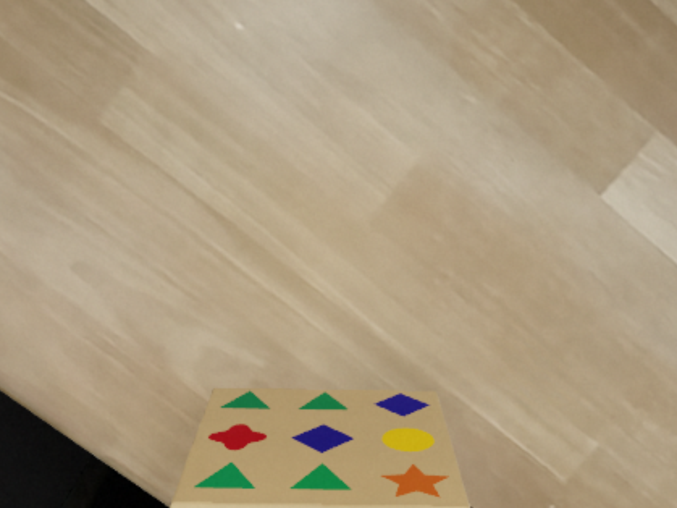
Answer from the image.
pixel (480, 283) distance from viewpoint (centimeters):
27.4
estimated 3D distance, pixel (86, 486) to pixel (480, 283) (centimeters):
37.8
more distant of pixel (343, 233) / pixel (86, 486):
pixel (86, 486)
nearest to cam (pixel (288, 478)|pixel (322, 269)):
pixel (288, 478)
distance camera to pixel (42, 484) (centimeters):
109.9
